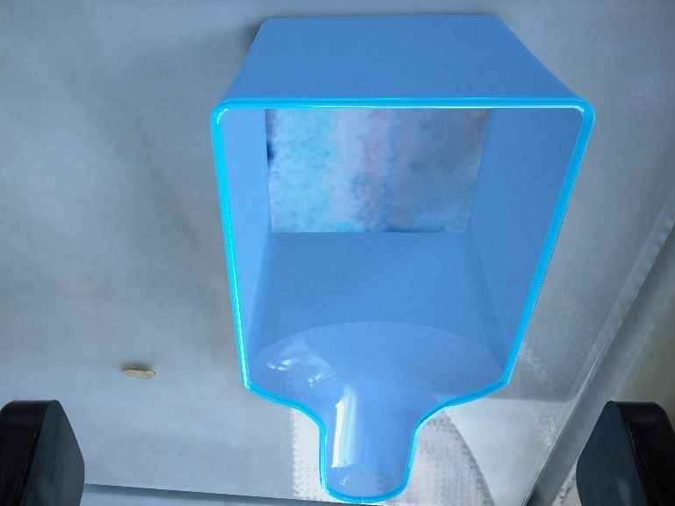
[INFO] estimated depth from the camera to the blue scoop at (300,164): 16.3 cm
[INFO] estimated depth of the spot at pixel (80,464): 10.8 cm
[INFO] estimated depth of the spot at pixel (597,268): 19.6 cm
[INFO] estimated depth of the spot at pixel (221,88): 15.4 cm
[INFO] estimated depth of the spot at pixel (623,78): 15.5 cm
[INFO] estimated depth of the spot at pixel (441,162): 16.2 cm
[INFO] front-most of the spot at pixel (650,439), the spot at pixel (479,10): The spot at pixel (650,439)
